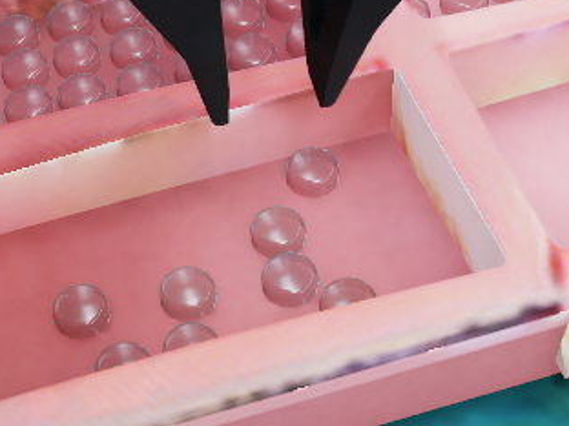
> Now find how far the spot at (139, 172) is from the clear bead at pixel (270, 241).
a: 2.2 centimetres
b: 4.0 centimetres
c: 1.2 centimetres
b
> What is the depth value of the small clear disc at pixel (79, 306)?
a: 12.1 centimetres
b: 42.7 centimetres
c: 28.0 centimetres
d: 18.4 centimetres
c
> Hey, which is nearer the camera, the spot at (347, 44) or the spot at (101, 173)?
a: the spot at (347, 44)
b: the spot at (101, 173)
a
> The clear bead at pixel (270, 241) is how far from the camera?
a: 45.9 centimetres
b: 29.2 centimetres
b
